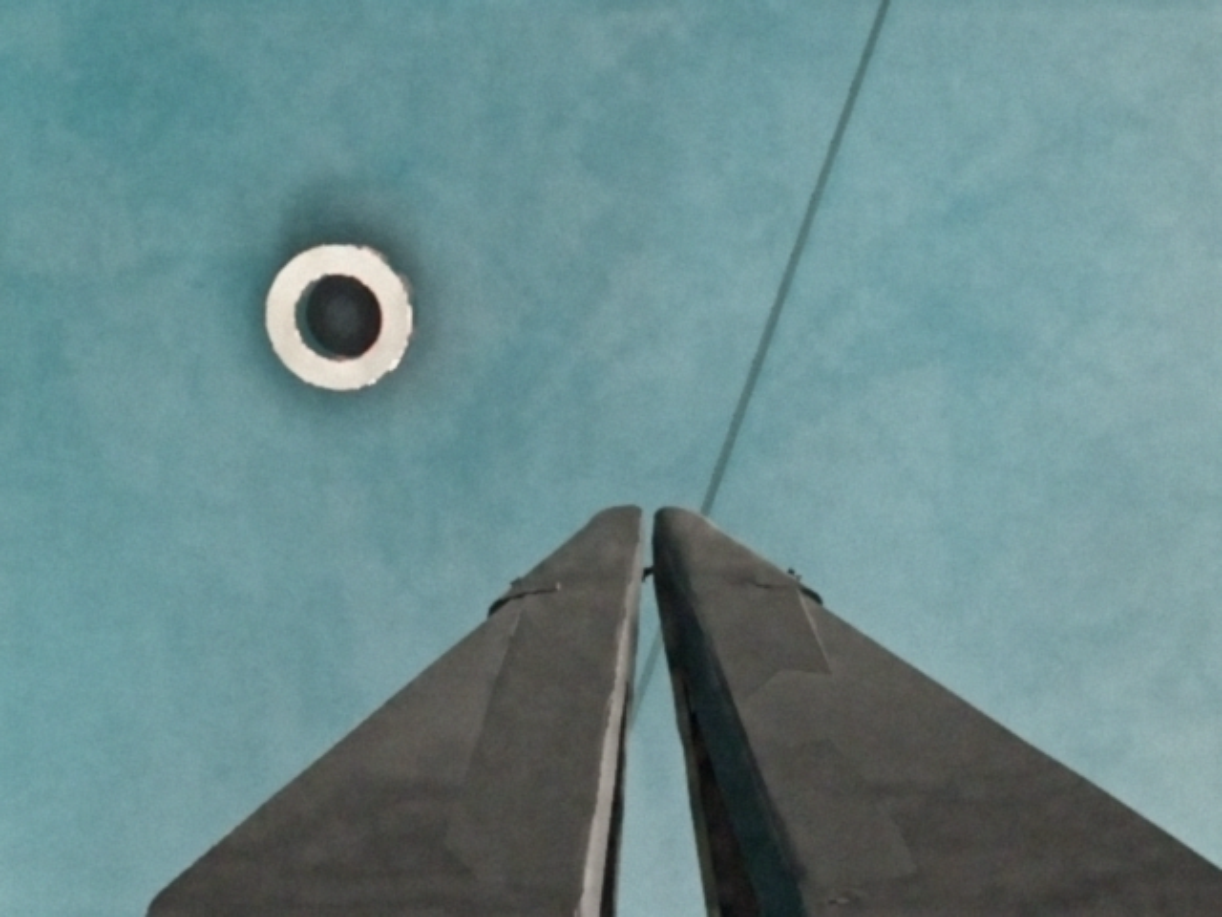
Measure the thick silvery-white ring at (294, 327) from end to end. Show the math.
Real span ≈ 2.6 cm
Edge pixels: (265, 317), (418, 317)
Apparent span = 418 − 265 = 153 px
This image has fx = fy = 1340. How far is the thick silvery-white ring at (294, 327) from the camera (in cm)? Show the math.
Distance = focal length × real span / apparent span = 1340 × 2.6 / 153 = 22.8 cm
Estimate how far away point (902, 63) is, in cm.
23.6
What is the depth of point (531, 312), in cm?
24.3
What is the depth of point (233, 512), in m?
0.248
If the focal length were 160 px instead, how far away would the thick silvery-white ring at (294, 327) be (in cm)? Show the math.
Distance = focal length × real span / apparent span = 160 × 2.6 / 153 = 2.7 cm
